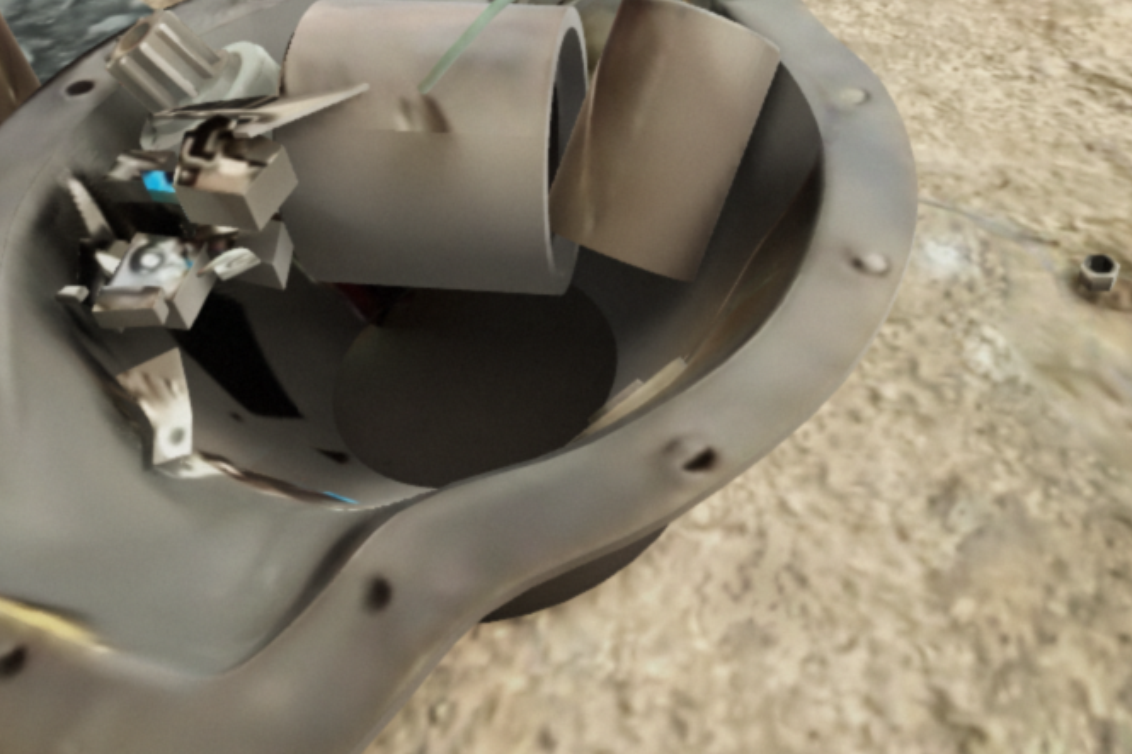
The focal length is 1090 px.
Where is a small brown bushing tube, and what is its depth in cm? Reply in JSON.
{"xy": [703, 85], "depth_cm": 39.4}
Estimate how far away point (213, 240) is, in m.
0.397
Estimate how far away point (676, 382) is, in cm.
34.5
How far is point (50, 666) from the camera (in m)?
0.265
